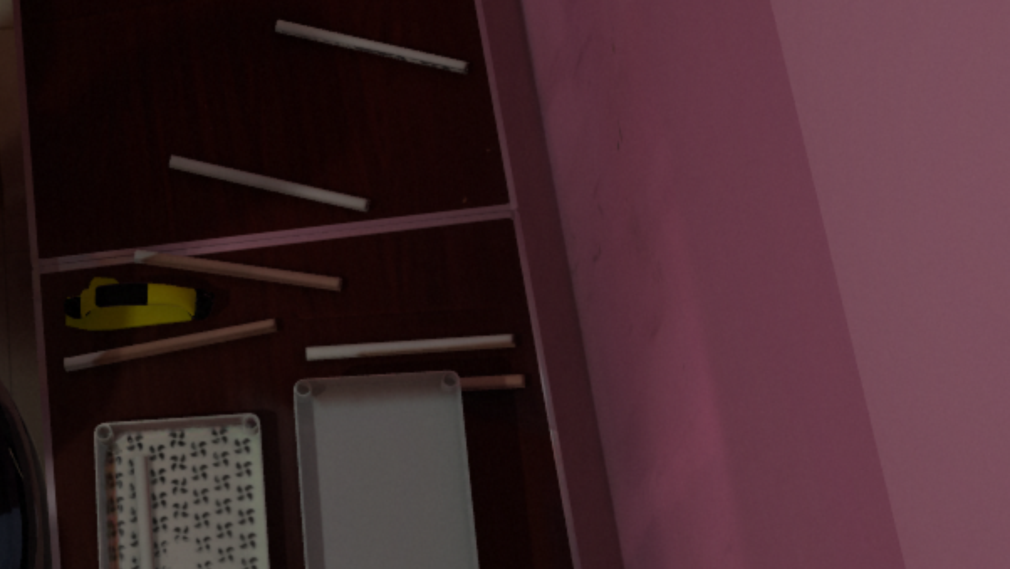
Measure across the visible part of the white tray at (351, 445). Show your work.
Actual span ~ 18.3 cm
Opposite edges: (303, 526), (472, 514)
Apparent span = sqrt((472 - 303)**2 + (526 - 514)**2) = 169 px
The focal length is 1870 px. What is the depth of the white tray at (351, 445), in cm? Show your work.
Distance from the camera = focal length * actual span / apparent span = 1870 * 18.3 / 169 = 202.5 cm
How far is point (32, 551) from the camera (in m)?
2.456
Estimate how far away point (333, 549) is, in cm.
201.2
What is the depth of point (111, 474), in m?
2.089
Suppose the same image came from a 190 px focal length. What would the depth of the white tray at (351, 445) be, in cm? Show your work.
Distance from the camera = focal length * actual span / apparent span = 190 * 18.3 / 169 = 20.6 cm
